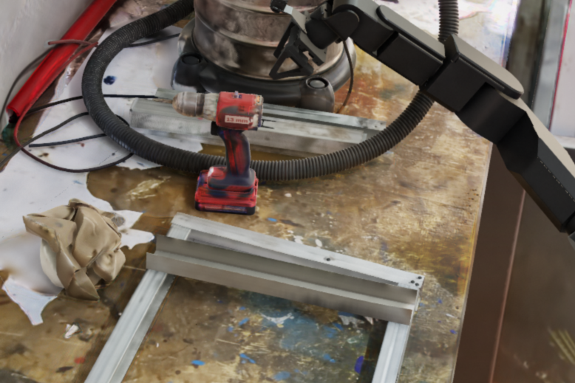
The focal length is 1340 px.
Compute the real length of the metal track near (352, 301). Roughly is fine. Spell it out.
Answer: forty-five centimetres
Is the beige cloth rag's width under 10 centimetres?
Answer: nope
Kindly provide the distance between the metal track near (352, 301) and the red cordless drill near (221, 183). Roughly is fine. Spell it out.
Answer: thirty-nine centimetres
